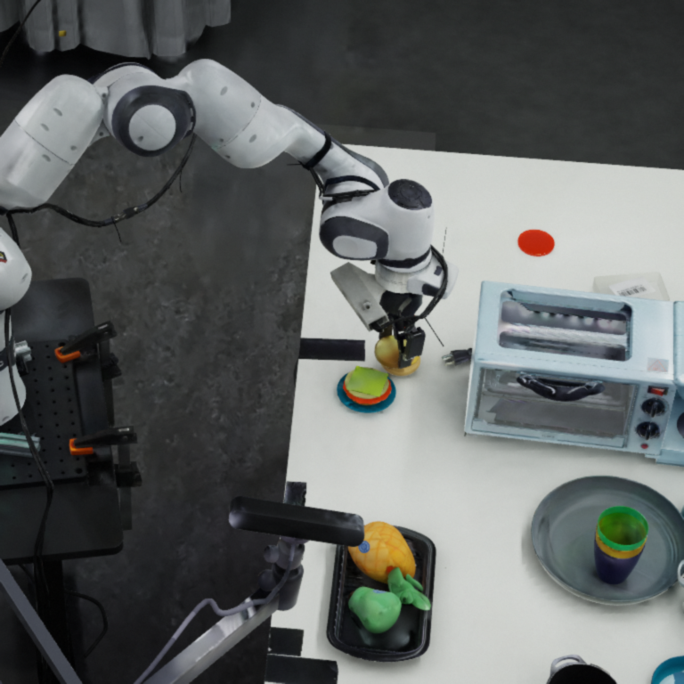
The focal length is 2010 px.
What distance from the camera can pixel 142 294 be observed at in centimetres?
458.8

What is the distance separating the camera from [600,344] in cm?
322.4

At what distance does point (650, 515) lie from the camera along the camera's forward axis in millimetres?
3192

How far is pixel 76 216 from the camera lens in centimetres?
315.7

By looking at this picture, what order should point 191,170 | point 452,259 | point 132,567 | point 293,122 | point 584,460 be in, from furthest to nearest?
point 191,170
point 132,567
point 452,259
point 584,460
point 293,122

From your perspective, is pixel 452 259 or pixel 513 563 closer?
pixel 513 563

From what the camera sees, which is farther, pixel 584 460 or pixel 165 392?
pixel 165 392

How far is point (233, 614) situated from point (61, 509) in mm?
635

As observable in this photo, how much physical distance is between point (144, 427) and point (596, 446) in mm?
1345

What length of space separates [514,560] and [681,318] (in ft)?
1.564

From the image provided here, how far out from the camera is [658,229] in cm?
367.8

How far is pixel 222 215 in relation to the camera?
15.709 ft

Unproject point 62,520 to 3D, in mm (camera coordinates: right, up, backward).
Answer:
(-432, -277, -3113)

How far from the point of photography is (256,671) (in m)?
3.883

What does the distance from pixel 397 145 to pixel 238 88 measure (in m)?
2.038

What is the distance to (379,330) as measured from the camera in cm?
313.7

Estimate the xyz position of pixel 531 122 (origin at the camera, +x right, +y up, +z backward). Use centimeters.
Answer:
(47.9, 55.6, -508.6)
